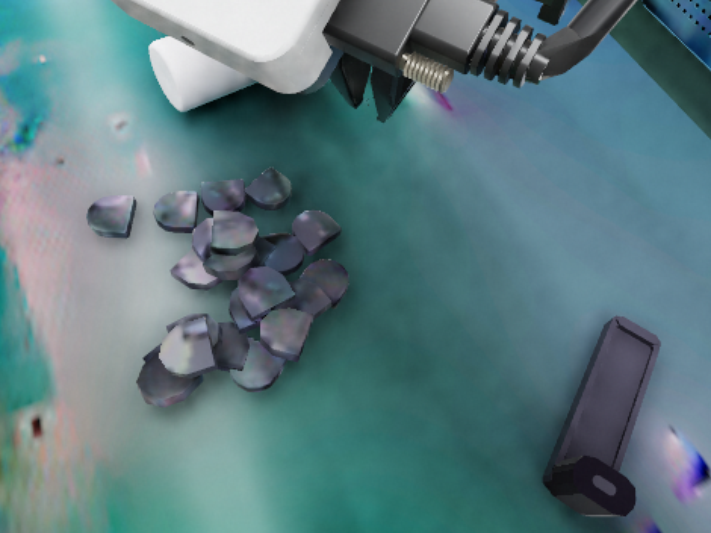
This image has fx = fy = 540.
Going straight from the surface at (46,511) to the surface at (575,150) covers 270 mm.
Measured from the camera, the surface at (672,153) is 281 mm away.
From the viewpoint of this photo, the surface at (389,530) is 180 mm away.
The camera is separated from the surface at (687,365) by 222 mm.
